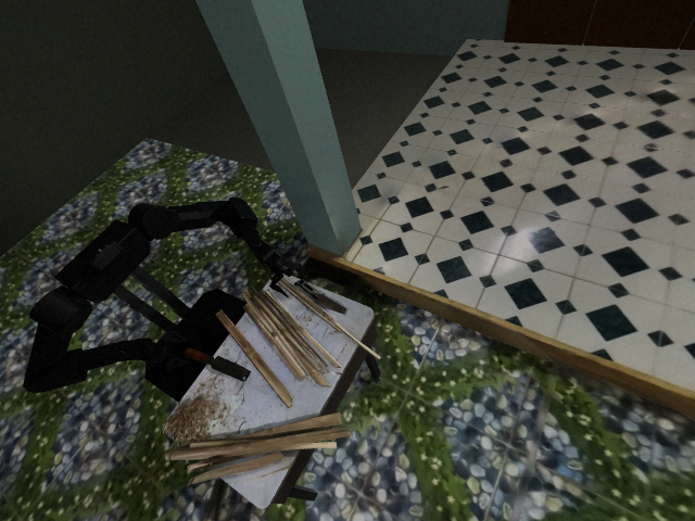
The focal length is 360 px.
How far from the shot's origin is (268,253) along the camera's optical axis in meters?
1.40

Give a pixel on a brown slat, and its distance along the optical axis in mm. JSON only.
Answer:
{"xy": [310, 368], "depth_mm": 1353}

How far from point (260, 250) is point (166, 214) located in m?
0.35

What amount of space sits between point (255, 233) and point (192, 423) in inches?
29.47

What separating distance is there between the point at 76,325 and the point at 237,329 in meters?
0.55

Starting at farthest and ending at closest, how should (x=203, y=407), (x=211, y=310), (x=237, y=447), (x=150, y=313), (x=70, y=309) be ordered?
(x=211, y=310) → (x=150, y=313) → (x=203, y=407) → (x=237, y=447) → (x=70, y=309)

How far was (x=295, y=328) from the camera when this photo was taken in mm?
1466

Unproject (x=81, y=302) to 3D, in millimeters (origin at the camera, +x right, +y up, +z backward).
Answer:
(-836, -132, -1124)

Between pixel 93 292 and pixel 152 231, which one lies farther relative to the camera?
pixel 152 231

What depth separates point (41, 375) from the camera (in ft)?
4.09

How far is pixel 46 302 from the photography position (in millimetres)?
1070

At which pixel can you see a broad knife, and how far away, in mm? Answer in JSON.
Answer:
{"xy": [200, 356], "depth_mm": 1441}

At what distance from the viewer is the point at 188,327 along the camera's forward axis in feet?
6.71

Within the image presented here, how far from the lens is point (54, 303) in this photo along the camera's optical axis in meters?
1.08

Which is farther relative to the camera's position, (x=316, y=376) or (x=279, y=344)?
(x=279, y=344)

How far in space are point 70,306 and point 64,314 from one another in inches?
1.03

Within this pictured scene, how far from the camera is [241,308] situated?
6.711ft

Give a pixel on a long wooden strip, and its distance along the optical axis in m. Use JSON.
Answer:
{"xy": [263, 369], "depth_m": 1.389}

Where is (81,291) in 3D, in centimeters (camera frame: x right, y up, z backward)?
(-82.9, -9.7, -111.4)

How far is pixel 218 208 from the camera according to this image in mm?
1501
